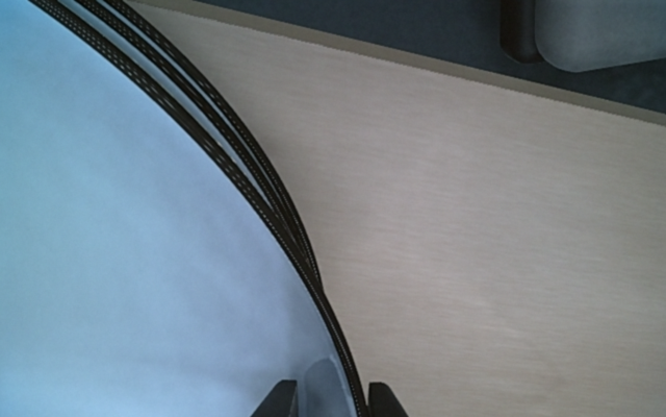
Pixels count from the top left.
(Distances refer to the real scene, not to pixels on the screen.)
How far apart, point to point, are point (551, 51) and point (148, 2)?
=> 62.1 cm
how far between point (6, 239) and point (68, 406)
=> 3.5 cm
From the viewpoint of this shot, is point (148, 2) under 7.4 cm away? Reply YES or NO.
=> NO
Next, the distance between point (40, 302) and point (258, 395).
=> 4.1 cm
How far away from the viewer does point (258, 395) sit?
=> 12.0 cm
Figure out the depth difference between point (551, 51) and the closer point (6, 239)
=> 57.0 cm
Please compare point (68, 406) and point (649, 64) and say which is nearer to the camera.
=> point (68, 406)
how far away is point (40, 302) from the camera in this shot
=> 11.5 cm
